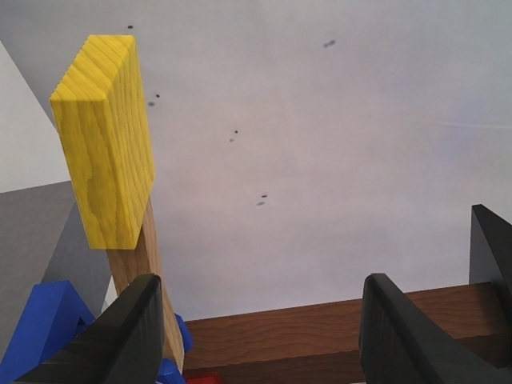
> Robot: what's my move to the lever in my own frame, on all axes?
left 4.1 cm / up 3.1 cm / forward 1.5 cm
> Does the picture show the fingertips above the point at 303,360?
yes
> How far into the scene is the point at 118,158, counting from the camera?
~14.1 cm
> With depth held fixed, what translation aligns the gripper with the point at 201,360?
left 2.9 cm / down 10.1 cm
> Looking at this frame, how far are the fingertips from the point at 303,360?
~13.1 cm
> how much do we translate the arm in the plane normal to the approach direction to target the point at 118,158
left 3.7 cm / up 3.8 cm
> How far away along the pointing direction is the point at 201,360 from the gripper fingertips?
~9.5 cm
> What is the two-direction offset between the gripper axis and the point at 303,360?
right 2.2 cm / down 9.4 cm
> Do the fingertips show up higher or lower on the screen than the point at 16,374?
higher
